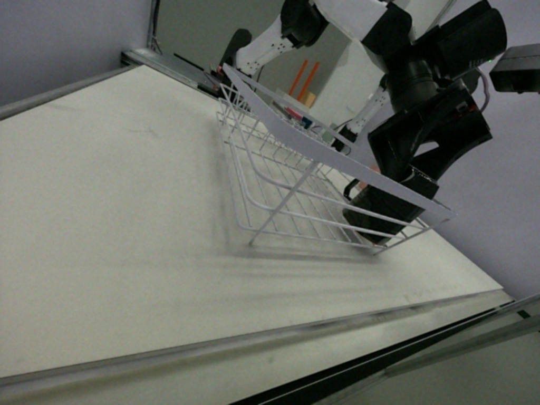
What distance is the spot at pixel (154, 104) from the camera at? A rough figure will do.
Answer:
Approximately 34 cm.
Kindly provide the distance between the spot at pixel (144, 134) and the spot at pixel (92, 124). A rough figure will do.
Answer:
Approximately 5 cm.
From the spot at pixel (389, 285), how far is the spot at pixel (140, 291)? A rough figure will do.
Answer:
Approximately 30 cm.
